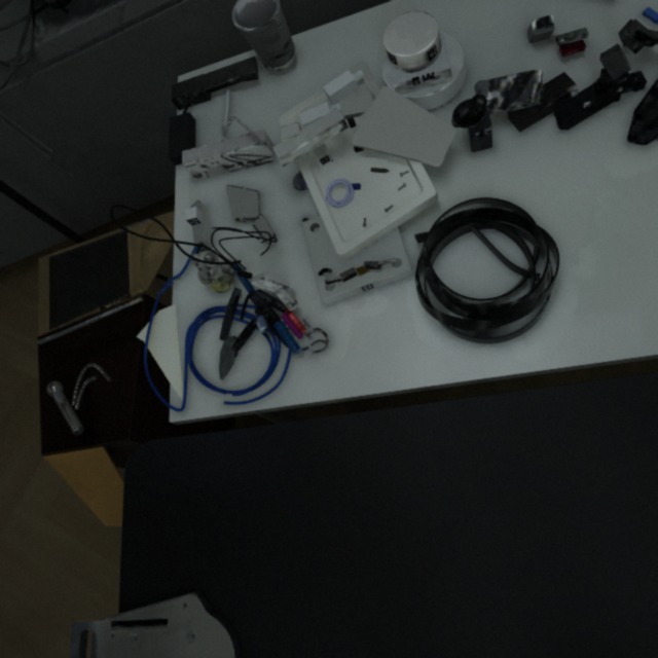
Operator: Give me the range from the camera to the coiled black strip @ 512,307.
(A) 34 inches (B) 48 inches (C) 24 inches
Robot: (A) 34 inches
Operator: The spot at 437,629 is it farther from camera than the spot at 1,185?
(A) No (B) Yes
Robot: (A) No
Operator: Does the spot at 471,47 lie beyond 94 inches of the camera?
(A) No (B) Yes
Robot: (A) No
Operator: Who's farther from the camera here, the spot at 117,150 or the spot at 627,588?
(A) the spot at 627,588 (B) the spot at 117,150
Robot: (B) the spot at 117,150
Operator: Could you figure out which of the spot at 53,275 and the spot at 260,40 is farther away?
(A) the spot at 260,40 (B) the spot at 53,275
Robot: (B) the spot at 53,275
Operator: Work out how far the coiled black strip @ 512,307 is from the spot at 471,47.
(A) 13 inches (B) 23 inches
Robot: (B) 23 inches
